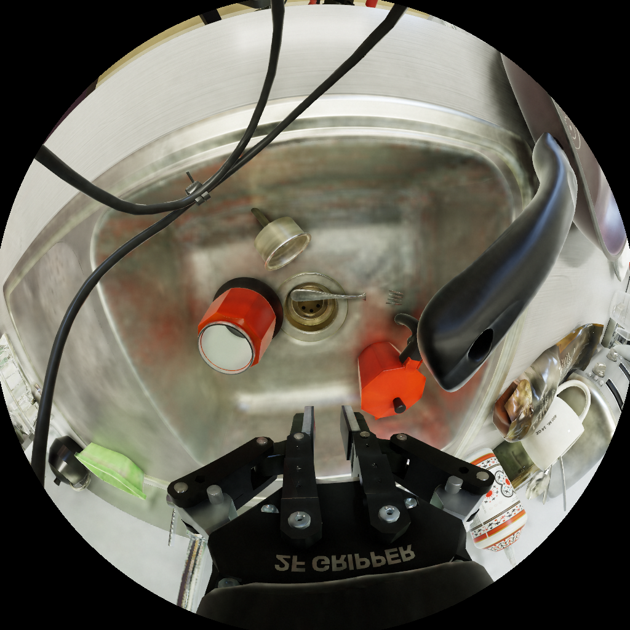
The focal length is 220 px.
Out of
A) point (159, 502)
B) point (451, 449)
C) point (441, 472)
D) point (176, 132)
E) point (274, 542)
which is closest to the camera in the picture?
point (274, 542)

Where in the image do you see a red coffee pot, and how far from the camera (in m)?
(382, 389), 0.282 m

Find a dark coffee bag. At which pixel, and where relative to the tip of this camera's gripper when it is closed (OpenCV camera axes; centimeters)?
(538,387), offset (26.3, 1.5, 1.5)

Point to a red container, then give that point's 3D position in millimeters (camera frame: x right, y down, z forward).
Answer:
(232,344), at (-121, 44, 309)

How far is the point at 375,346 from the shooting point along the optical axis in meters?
0.351

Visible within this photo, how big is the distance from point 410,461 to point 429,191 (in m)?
0.285

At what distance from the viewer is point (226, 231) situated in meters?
0.279

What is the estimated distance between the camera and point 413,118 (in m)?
0.091

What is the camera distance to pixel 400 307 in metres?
0.338

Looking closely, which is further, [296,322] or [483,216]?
[296,322]

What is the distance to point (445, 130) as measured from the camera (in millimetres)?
93

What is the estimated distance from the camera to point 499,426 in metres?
0.194

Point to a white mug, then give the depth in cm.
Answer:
(528, 446), 17.6 cm

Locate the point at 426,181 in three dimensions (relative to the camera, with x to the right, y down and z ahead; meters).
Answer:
(0.132, -0.157, 0.206)

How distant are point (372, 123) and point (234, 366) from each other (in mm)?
281

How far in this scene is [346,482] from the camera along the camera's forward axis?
69 mm

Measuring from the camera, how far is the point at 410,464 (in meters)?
0.082

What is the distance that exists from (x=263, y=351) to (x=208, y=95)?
269mm

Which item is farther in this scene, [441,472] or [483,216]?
[483,216]

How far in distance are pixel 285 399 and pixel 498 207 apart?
0.420 m

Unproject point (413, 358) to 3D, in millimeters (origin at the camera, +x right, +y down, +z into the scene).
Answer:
(129, 57, 267)
